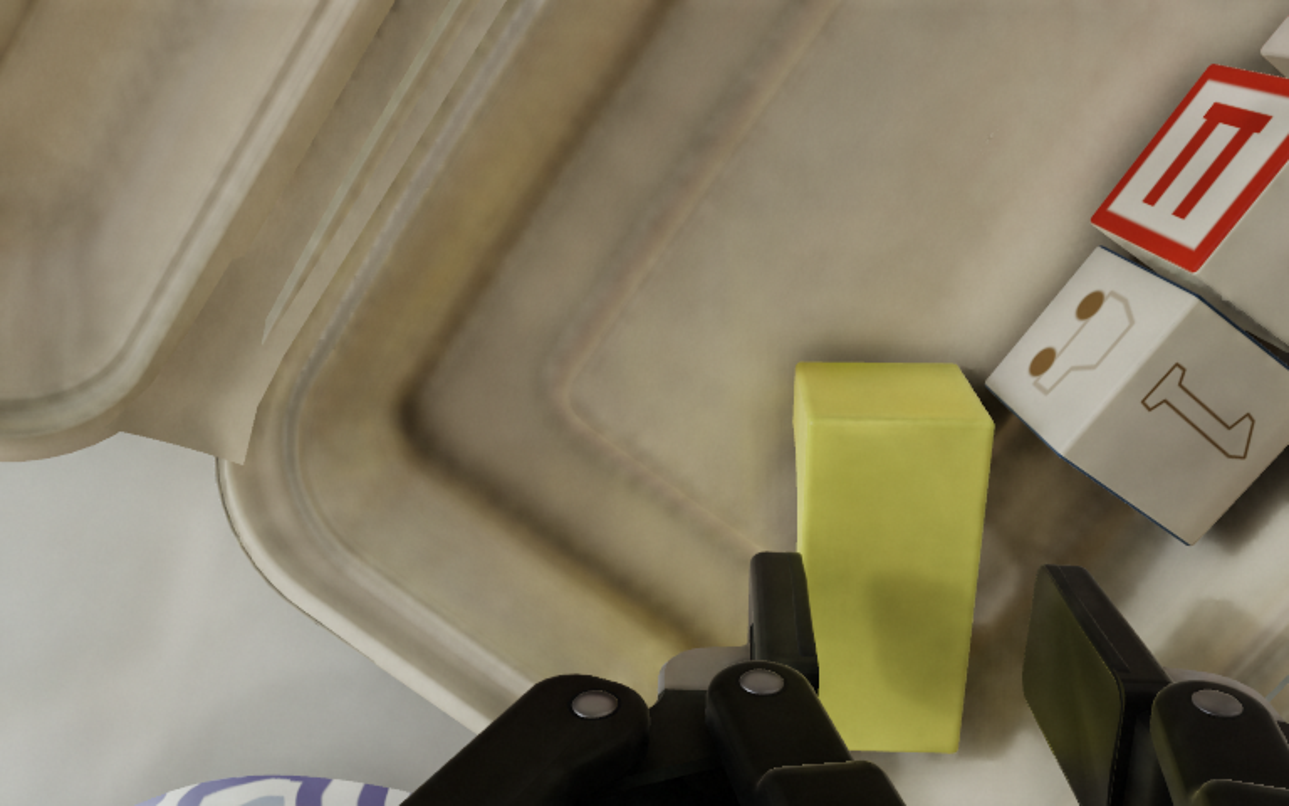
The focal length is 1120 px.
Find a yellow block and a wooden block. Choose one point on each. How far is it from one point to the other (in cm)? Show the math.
Yellow block: at (861, 481), depth ≈ 17.1 cm
Wooden block: at (1150, 346), depth ≈ 16.1 cm
Difference in the image plane ≈ 4.4 cm
Depth difference = 17.1 - 16.1 = 1.0 cm
Distance = √(difference in the image plane² + depth difference²) = √(4.4² + 1.0²) = 4.5 cm
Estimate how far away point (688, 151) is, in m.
0.191
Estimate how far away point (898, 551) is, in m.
0.175
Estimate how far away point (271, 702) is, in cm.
22.8
